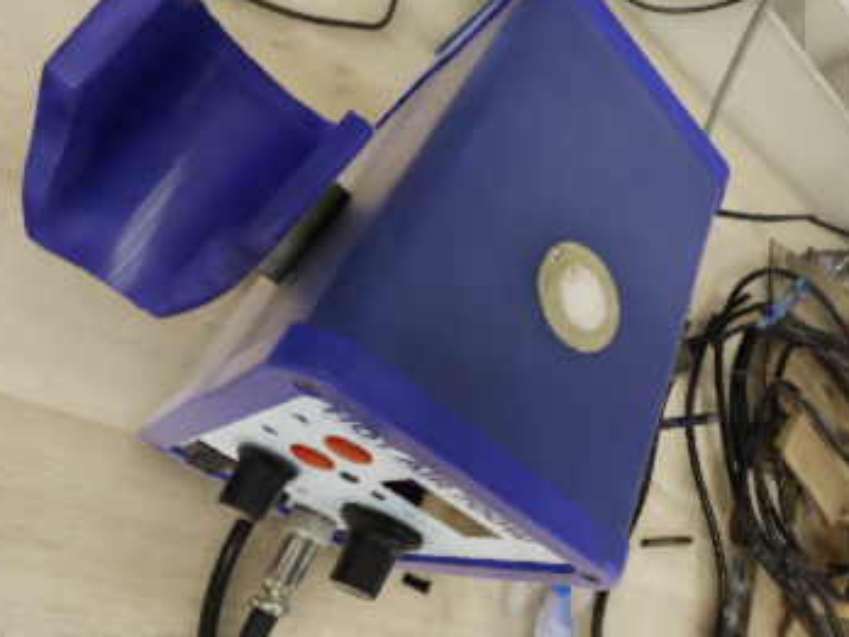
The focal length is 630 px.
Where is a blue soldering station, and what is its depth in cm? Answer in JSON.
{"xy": [350, 394], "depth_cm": 11.2}
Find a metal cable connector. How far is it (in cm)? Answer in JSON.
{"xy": [291, 552], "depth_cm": 20.3}
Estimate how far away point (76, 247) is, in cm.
14.7
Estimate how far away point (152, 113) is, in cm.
14.4
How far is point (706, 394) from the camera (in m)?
0.436
